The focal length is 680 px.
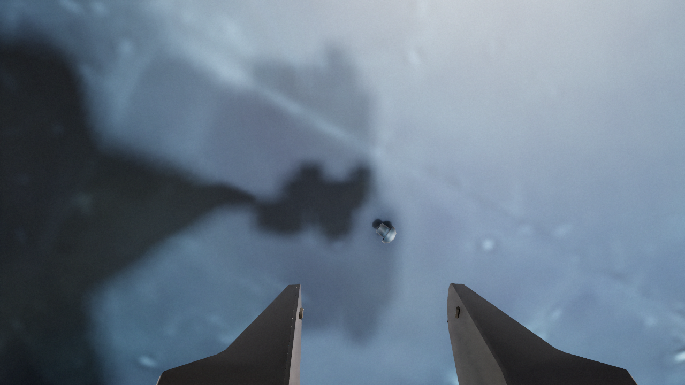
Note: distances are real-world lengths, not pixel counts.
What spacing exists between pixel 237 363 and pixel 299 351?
0.03 m

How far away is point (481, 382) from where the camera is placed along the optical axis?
76 millimetres

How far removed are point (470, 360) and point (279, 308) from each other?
25mm

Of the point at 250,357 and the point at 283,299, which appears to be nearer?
the point at 250,357

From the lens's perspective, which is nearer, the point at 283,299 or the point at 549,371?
the point at 549,371

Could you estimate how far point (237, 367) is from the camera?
0.07 m

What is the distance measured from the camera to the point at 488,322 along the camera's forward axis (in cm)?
8.1

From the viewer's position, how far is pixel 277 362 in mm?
69

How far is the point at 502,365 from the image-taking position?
68mm

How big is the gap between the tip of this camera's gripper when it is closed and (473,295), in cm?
1.6

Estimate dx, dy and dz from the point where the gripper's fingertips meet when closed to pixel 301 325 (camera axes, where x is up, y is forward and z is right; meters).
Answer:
(-0.003, -0.003, -0.012)

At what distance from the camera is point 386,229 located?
0.15m

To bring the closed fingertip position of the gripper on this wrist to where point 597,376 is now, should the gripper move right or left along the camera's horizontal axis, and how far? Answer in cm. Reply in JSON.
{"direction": "right", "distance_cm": 1.9}

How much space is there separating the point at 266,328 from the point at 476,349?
2.4cm

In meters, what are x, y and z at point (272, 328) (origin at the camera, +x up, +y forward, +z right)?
(-0.016, 0.079, -0.008)

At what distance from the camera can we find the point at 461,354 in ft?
0.29

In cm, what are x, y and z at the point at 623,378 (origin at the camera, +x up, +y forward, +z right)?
(-1.8, 6.5, 2.7)

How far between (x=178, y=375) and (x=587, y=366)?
40 mm

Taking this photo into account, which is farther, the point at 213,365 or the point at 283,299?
the point at 283,299

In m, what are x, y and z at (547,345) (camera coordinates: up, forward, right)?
(-0.016, 0.073, 0.022)

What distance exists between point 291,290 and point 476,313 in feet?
0.09

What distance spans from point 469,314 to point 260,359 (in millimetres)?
28

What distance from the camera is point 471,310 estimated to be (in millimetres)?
86

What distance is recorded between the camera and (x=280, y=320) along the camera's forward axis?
0.269 ft
